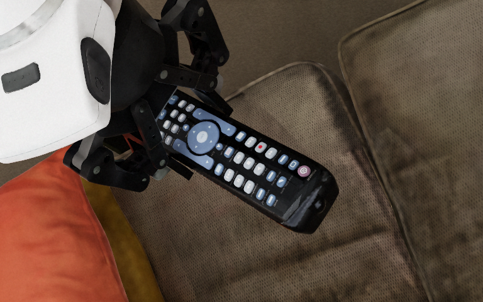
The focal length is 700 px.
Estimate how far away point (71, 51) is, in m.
0.328
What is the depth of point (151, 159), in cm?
48.1
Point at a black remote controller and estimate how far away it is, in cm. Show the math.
Position in the image: (272, 169)
Edges: (227, 191), (262, 133)
Span in the image = sqrt((262 - 227)^2 + (191 - 133)^2) = 68 px
Physical span ≈ 4.8 cm
Distance = focal length * physical span / span in the image = 700 * 4.8 / 68 = 49.4 cm
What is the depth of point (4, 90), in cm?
33.7
